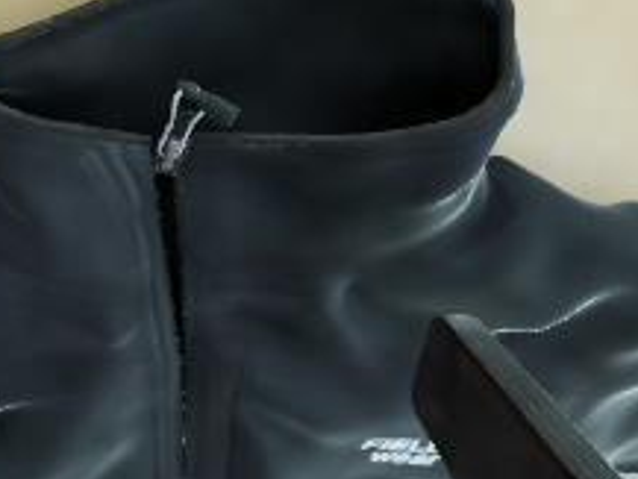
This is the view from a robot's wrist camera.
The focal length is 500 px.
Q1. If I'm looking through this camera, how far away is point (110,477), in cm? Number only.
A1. 25.3

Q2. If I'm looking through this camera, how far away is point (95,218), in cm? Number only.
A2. 16.0

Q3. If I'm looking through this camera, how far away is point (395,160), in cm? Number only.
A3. 16.0

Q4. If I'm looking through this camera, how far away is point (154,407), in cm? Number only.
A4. 23.2

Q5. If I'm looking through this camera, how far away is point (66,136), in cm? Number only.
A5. 13.5

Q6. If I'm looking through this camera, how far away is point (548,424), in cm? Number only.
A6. 8.1

